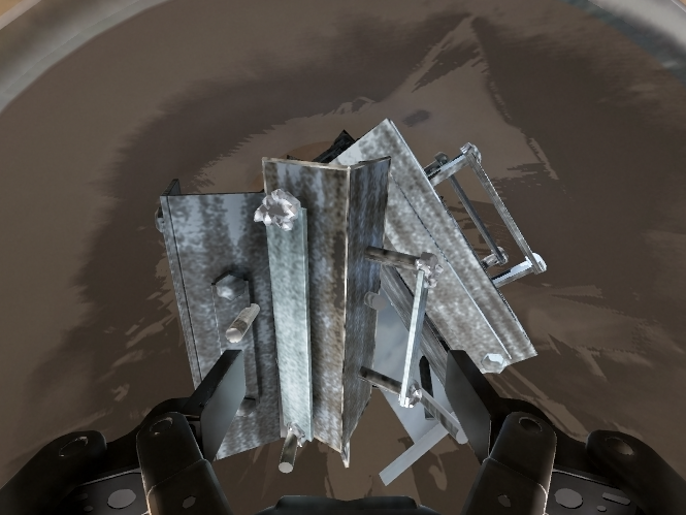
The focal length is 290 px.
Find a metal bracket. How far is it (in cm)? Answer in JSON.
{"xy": [416, 226], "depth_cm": 16.5}
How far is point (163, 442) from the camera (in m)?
0.074
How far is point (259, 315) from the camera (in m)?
0.165
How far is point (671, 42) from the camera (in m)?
0.071
